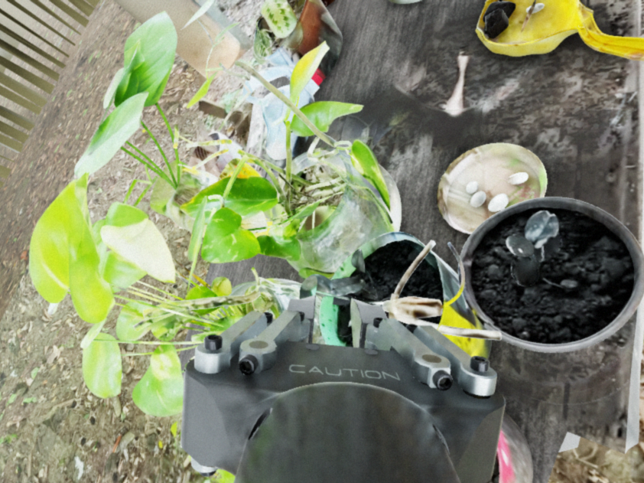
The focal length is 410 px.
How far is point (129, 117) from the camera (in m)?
0.444
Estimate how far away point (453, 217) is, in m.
0.478
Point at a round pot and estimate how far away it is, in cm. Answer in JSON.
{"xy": [520, 285], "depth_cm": 32.0}
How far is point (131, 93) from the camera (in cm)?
49.3
